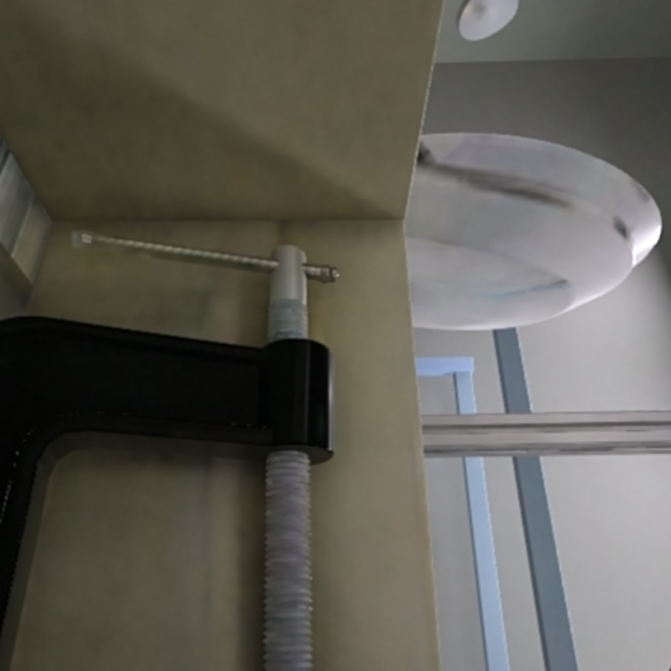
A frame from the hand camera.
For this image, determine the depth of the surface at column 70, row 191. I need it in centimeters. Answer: Approximately 24.4 cm.
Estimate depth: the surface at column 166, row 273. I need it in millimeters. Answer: Approximately 242 mm.
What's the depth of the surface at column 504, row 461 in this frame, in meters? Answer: Approximately 1.890 m.
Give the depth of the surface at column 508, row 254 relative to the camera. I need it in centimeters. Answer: Approximately 45.9 cm.
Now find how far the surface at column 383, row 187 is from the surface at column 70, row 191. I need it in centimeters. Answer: Approximately 13.9 cm.
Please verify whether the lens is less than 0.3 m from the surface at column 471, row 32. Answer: Nope.
